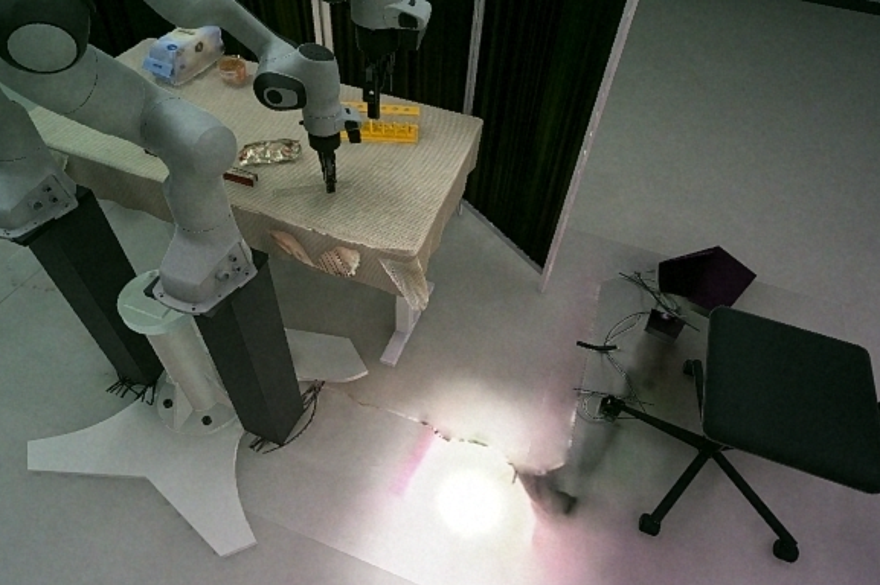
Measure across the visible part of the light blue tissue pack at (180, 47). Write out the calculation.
Actual span ~ 14.5 cm
Edge pixels: (171, 32), (197, 74)
Span in pixels = sqrt((197 - 171)**2 + (74 - 32)**2) = 49 px
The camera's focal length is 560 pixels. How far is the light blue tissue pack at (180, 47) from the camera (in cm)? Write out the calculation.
Depth = focal length * actual span / span in pixels = 560 * 14.5 / 49 = 165.7 cm
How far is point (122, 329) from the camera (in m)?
1.633
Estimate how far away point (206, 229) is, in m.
1.089
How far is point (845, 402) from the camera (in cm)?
140.0
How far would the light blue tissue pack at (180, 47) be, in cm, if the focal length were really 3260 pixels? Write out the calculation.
Depth = focal length * actual span / span in pixels = 3260 * 14.5 / 49 = 964.7 cm
